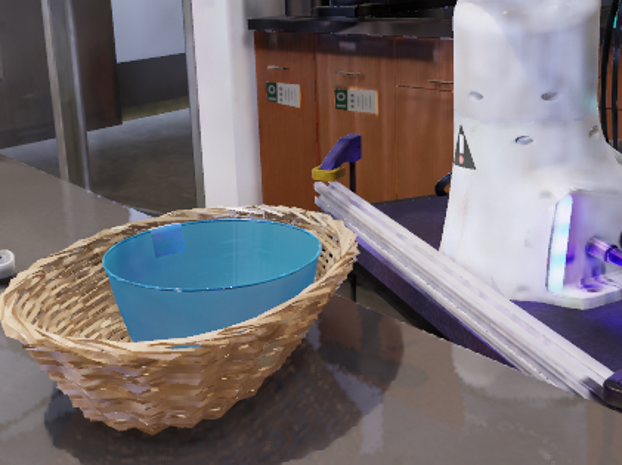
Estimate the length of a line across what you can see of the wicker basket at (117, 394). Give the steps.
True span: about 16.5 cm
Edges: (40, 366), (355, 256)
Span in pixels = sqrt((355 - 40)^2 + (366 - 256)^2) = 334 px
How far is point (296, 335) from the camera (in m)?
0.447
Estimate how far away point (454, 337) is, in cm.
69.5
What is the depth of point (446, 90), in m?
2.622
